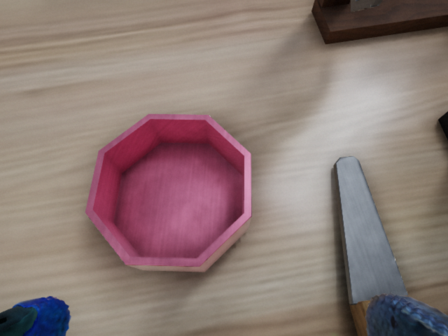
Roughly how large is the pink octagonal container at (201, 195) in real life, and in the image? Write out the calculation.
Real size ≈ 6.6 cm
Opposite edges: (89, 190), (251, 194)
Size in the image = √((251 − 89)² + (194 − 190)²) = 162 px
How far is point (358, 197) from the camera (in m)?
0.139
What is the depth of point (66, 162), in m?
0.155
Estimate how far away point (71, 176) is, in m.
0.152
